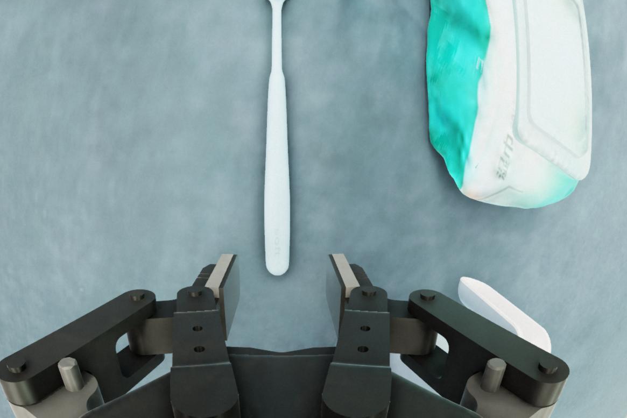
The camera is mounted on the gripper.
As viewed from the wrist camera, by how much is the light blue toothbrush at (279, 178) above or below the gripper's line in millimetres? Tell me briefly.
Estimate: 36 millimetres up.
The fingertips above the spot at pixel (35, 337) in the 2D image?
Yes.
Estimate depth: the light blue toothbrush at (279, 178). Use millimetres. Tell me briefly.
Somewhere near 197 millimetres.
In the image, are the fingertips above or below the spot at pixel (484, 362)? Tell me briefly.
The fingertips appear above the spot at pixel (484, 362) in the image.
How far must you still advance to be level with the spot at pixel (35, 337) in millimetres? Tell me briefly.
Estimated 58 millimetres.
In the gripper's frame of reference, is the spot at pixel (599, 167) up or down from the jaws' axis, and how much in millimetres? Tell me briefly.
Offset is 40 millimetres up.
